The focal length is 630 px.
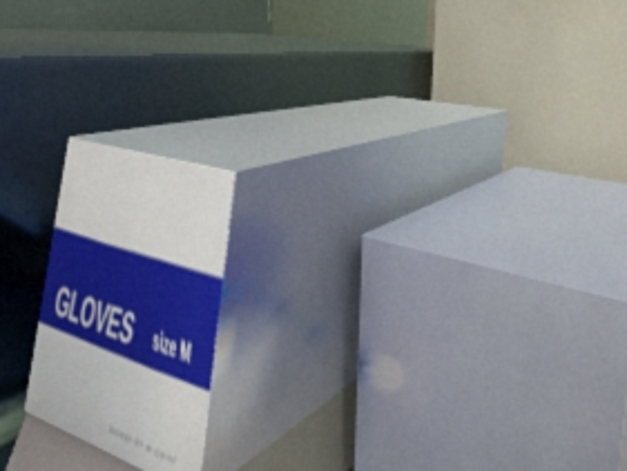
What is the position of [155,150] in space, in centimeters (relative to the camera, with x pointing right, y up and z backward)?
(-4.9, 2.9, -22.2)

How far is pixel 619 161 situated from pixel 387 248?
0.214m

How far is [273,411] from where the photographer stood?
238mm

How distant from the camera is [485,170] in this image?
1.084 ft

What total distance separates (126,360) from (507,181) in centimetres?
18.3

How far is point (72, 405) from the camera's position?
25.2 cm

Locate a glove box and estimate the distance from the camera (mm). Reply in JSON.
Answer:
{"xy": [244, 262], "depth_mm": 207}

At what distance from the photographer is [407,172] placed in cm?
26.8

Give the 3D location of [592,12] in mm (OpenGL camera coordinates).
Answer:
(170, 136, -348)

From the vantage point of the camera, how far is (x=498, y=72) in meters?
0.400

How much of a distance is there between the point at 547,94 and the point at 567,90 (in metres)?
0.014

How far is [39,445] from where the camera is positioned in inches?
10.16

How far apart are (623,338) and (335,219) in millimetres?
106

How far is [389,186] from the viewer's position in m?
0.260

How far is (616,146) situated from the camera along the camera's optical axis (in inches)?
14.22

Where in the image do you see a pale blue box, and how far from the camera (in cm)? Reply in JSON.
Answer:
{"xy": [465, 387], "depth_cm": 22.3}
